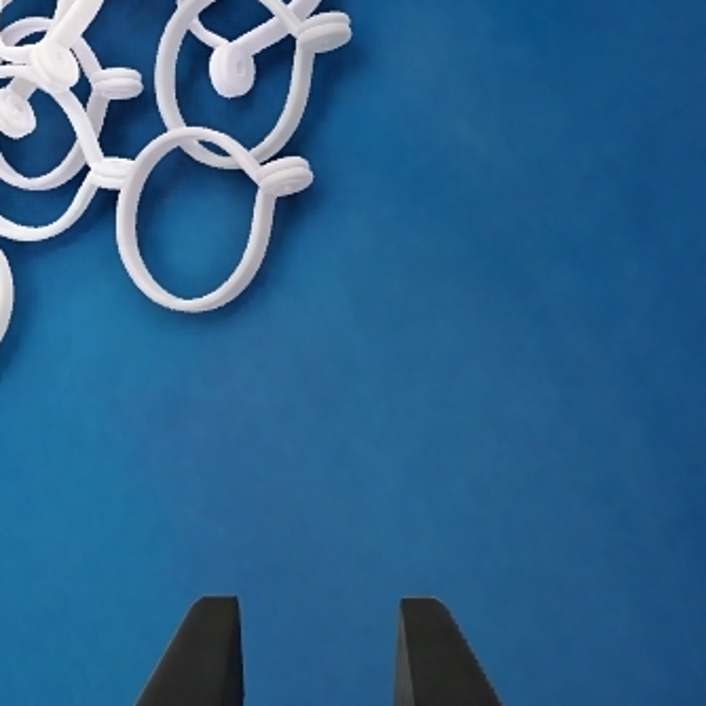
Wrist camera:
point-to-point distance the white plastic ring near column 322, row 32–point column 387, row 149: 30 millimeters
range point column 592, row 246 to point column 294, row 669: 112 millimeters
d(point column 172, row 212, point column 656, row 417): 135 millimeters
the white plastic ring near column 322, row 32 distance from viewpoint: 292 millimeters
